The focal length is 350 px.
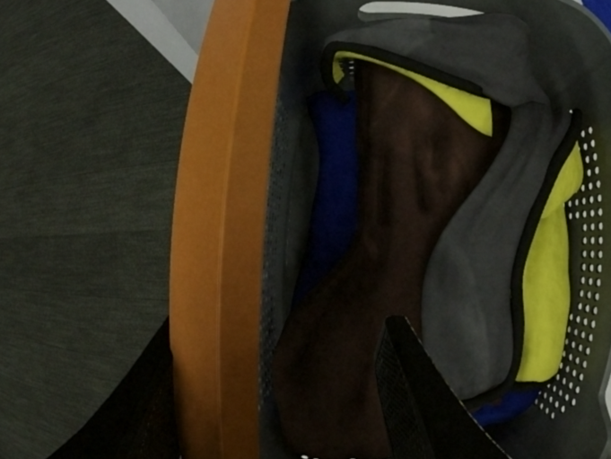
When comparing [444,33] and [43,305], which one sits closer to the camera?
[444,33]

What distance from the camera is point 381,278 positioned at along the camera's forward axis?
24.6cm

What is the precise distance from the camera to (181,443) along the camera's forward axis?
3.15 inches

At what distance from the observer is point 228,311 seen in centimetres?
6.5

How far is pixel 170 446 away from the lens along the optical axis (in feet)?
0.254

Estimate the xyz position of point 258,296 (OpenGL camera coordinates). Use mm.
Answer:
(-9, -14, -69)

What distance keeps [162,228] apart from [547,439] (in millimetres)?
1214

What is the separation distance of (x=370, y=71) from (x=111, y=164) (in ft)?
4.164

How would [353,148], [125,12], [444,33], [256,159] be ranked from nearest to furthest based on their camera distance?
1. [256,159]
2. [125,12]
3. [444,33]
4. [353,148]

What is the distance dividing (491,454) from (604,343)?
0.680 ft

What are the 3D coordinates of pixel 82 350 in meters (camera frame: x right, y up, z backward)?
(-0.941, -0.514, -1.204)

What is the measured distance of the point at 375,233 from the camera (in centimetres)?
26.2

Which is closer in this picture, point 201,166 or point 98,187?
point 201,166

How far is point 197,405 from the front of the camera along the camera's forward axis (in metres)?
0.070

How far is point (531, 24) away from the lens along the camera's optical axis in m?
0.184

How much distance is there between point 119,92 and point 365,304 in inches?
55.75

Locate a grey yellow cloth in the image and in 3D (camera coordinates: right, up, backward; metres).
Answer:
(463, 299), at (0.105, -0.047, -0.213)

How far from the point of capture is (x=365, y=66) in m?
0.251
